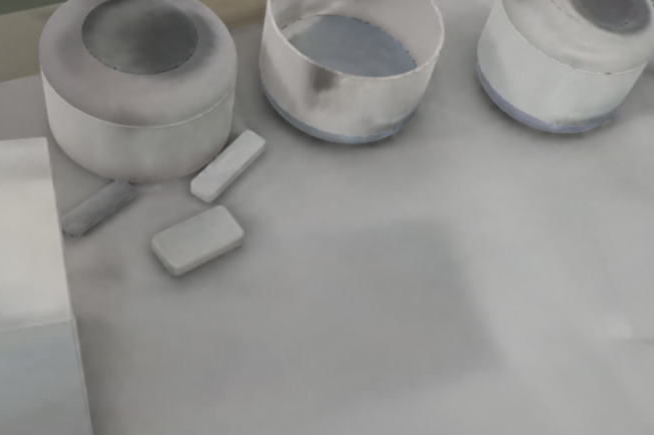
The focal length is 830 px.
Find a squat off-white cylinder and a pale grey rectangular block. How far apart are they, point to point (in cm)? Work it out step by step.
Squat off-white cylinder: at (171, 48), depth ~ 60.1 cm
Pale grey rectangular block: at (203, 240), depth ~ 60.1 cm
Difference in the image plane ~ 14.1 cm
Depth difference = 60.1 - 60.1 = 0.0 cm
Distance = sqrt(difference in the image plane**2 + depth difference**2) = sqrt(14.1**2 + 0.0**2) = 14.1 cm
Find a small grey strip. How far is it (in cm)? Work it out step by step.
Position in the image: (72, 218)
Edge pixels: (63, 230), (130, 185)
Apparent size = sqrt((130 - 63)**2 + (230 - 185)**2) = 81 px
Physical size ~ 6.1 cm
Depth = focal length * physical size / apparent size = 830 * 6.1 / 81 = 62.5 cm
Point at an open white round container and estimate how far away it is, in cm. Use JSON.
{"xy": [328, 24], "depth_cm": 74.6}
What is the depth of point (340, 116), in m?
0.652
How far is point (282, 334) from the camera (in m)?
0.589
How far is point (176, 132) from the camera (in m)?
0.599
